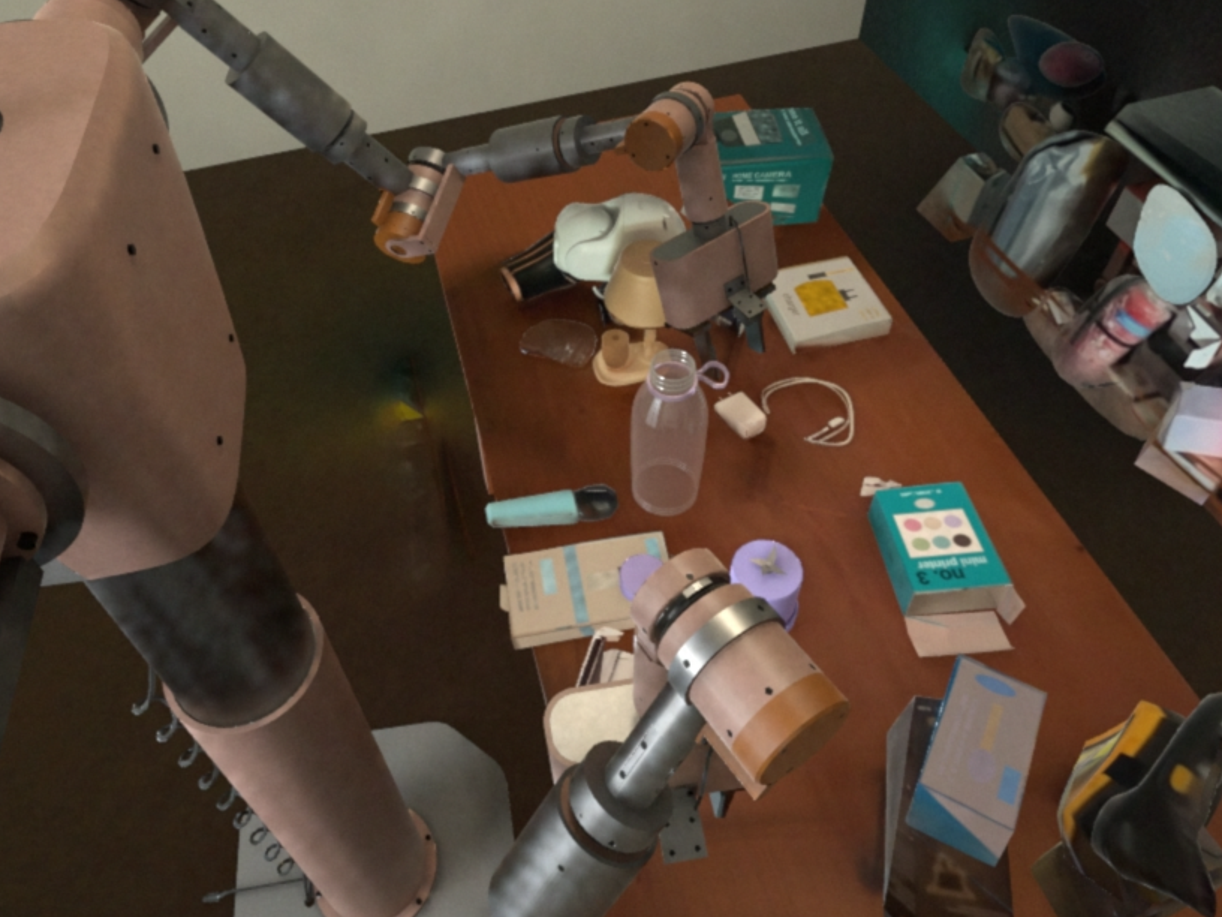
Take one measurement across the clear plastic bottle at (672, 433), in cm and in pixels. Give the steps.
Real size: about 8.1 cm
Endpoints: (630, 422), (705, 442)
Size in pixels = sqrt((705 - 630)^2 + (442 - 422)^2) = 78 px
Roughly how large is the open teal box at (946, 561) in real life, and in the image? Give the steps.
Real size: about 17.3 cm
Endpoints: (920, 485), (977, 651)
Size in pixels = sqrt((977 - 920)^2 + (651 - 485)^2) = 176 px
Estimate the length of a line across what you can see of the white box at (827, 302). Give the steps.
Real size: about 13.7 cm
Endpoints: (771, 316), (874, 292)
Size in pixels = sqrt((874 - 771)^2 + (316 - 292)^2) = 106 px
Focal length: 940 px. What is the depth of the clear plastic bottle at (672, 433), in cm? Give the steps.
Distance from the camera = focal length * real size / size in pixels = 940 * 8.1 / 78 = 97.6 cm
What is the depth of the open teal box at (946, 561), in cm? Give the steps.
Distance from the camera = focal length * real size / size in pixels = 940 * 17.3 / 176 = 92.4 cm
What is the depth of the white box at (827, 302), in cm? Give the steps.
Distance from the camera = focal length * real size / size in pixels = 940 * 13.7 / 106 = 121.5 cm
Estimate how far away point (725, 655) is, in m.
0.409
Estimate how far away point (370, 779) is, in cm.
124.2
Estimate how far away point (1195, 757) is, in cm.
64.4
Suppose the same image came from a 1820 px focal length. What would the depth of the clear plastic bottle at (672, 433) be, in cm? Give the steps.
Distance from the camera = focal length * real size / size in pixels = 1820 * 8.1 / 78 = 189.0 cm
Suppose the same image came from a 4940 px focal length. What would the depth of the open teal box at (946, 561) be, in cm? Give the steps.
Distance from the camera = focal length * real size / size in pixels = 4940 * 17.3 / 176 = 485.6 cm
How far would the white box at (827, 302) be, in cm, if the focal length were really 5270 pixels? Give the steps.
Distance from the camera = focal length * real size / size in pixels = 5270 * 13.7 / 106 = 681.1 cm
